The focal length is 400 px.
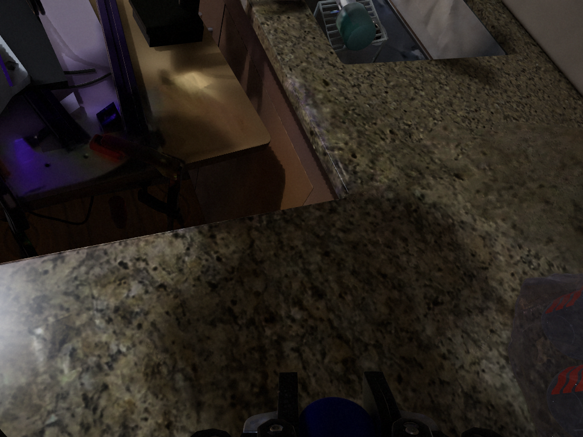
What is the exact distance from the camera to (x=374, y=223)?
1.461ft

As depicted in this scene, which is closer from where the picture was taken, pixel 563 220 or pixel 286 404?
pixel 286 404

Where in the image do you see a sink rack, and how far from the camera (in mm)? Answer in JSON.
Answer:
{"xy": [320, 6], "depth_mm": 675}

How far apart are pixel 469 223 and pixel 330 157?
0.19 meters

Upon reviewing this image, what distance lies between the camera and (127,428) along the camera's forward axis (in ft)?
0.95

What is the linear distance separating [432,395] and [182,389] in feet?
0.74

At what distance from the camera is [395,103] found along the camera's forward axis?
1.825ft

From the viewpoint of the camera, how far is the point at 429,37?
0.89 meters

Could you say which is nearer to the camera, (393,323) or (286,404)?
(286,404)

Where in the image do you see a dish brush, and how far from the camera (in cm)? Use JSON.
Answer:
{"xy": [350, 30], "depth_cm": 60.2}

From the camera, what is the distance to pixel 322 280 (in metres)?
0.39

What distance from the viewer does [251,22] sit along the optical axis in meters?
0.58

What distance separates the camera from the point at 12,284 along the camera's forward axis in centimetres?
31.3

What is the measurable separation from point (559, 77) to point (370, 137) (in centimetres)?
46.9

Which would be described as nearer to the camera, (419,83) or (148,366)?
(148,366)

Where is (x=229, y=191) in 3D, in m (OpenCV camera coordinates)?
(-0.145, -0.063, 0.940)

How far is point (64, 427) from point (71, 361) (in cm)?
4.4

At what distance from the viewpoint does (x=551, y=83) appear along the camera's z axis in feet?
2.33

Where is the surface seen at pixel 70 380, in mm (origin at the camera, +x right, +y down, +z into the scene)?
(-163, 119, 294)
